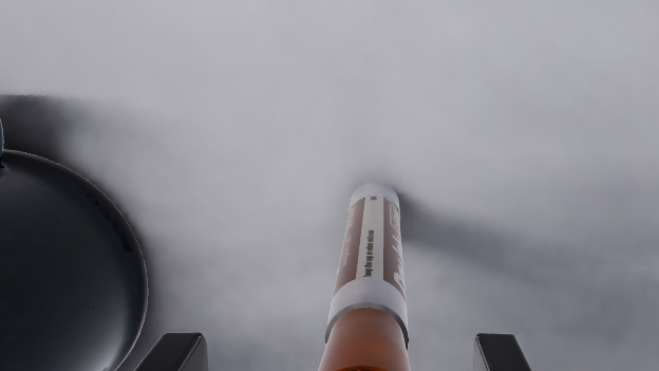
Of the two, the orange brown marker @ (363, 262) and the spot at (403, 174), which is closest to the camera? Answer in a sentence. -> Depth-wise, of the orange brown marker @ (363, 262) and the spot at (403, 174), the nearer is the orange brown marker @ (363, 262).
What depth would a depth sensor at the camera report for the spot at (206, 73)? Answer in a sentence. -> Seen from the camera, the spot at (206, 73) lies at a depth of 7.7 in.
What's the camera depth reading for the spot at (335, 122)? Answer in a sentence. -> The distance between the lens and the spot at (335, 122) is 7.7 in.
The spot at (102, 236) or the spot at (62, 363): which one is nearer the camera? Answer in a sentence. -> In the depth comparison of the spot at (102, 236) and the spot at (62, 363), the closer one is the spot at (62, 363).
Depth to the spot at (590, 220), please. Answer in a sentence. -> Judging by eye, the spot at (590, 220) is 7.7 in from the camera.
